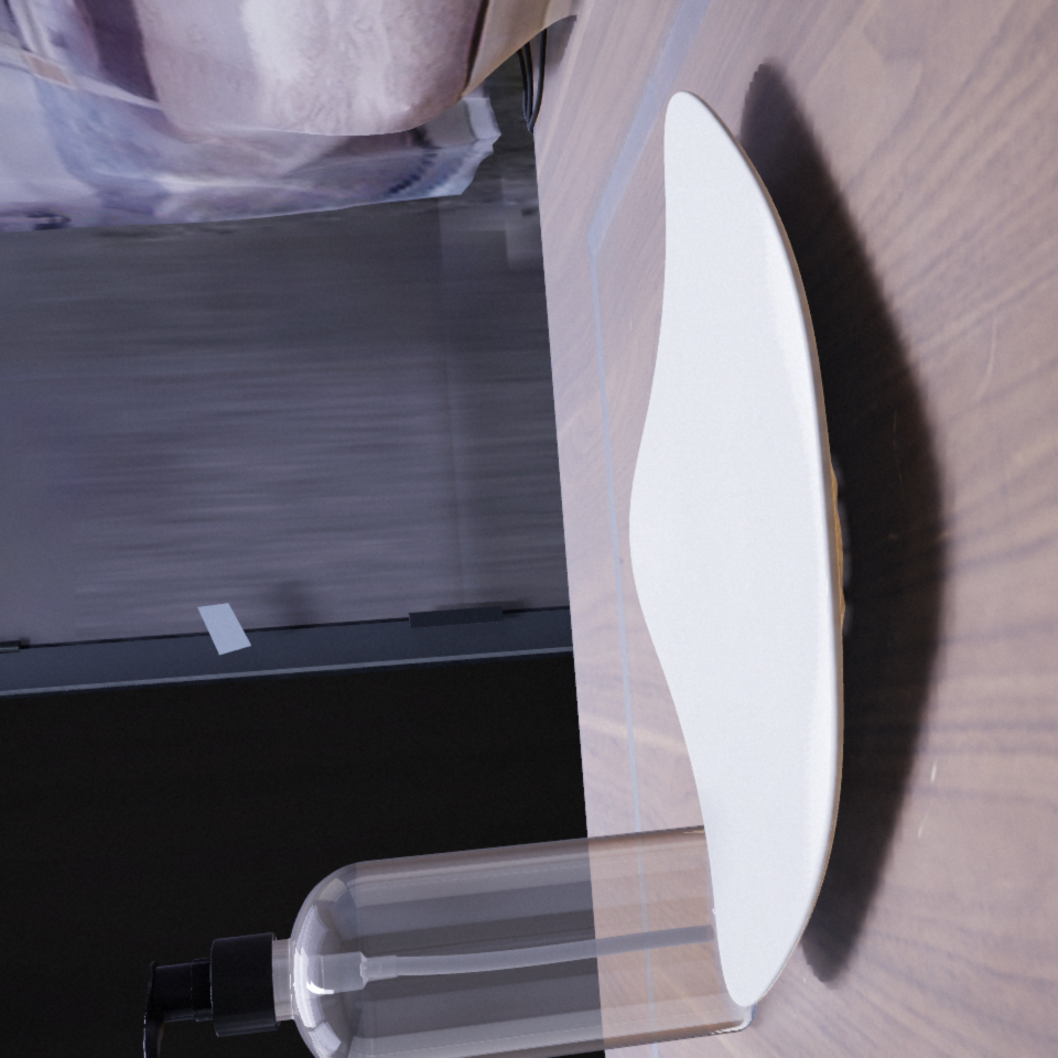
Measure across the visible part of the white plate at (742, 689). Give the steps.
Real span ≈ 23.5 cm
Edge pixels: (698, 96), (773, 986)
Span in the image = sqrt((773 - 698)^2 + (986 - 96)^2) = 893 px
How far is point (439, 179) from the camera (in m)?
1.207
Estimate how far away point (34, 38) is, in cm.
82.9
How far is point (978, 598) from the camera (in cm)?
30.6
